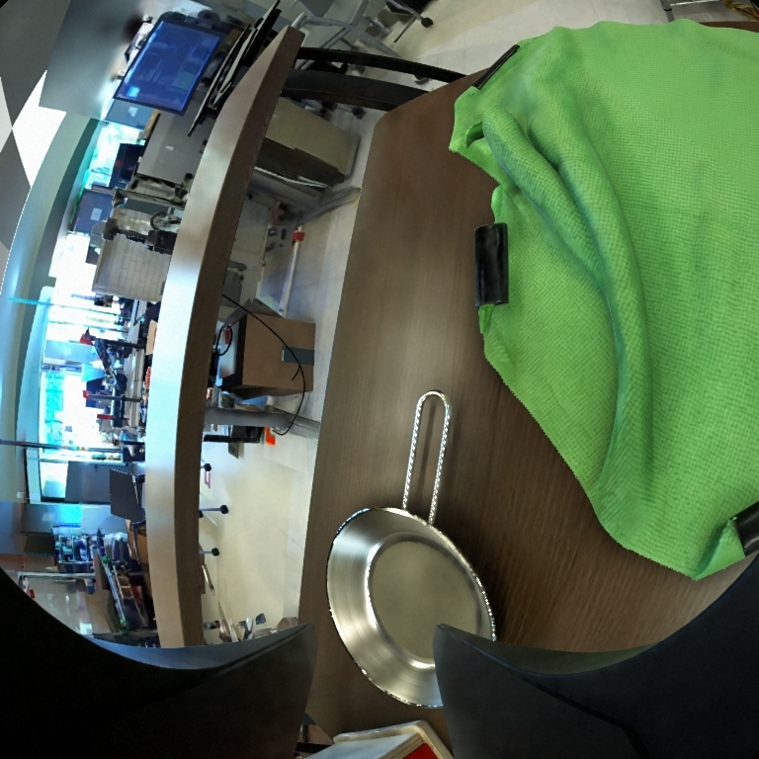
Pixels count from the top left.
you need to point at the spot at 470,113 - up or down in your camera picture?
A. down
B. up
B. up
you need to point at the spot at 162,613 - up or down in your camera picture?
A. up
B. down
B. down
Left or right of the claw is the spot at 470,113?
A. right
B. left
A. right
